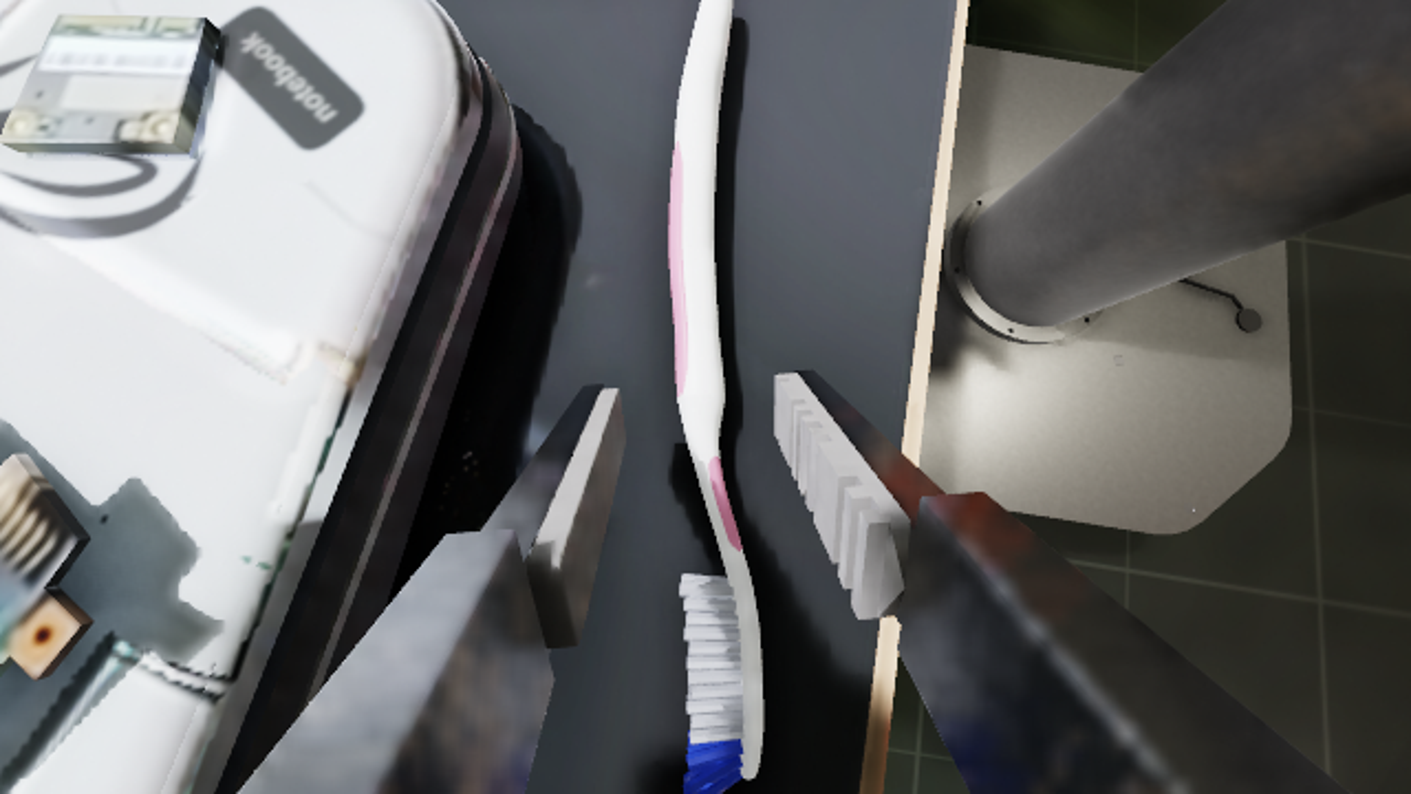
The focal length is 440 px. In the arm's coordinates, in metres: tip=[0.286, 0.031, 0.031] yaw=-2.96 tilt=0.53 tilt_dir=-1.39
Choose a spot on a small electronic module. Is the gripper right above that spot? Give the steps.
Small electronic module: pixel (98, 62)
Going straight down, the gripper lands at: (700, 417)
Error right in the picture ≈ -0.103 m
Error up in the picture ≈ 0.068 m
Picture right, in the arm's axes = (cos(yaw), sin(yaw)) = (cos(-2.96), sin(-2.96)) = (-0.984, -0.181)
Picture up, in the arm's axes = (-sin(yaw), cos(yaw)) = (0.181, -0.984)
Move = error right × picture right + error up × picture up = -0.103 × (-0.984, -0.181) + 0.068 × (0.181, -0.984) = (0.114, -0.048) m
Target = tip + move = (0.286, 0.031) + (0.114, -0.048) = (0.400, -0.017) m
Length of the move = √(0.114² + (-0.048)²) = 0.124 m
Lined up (within 0.02 m)? 0.124 ≥ 0.02, so no
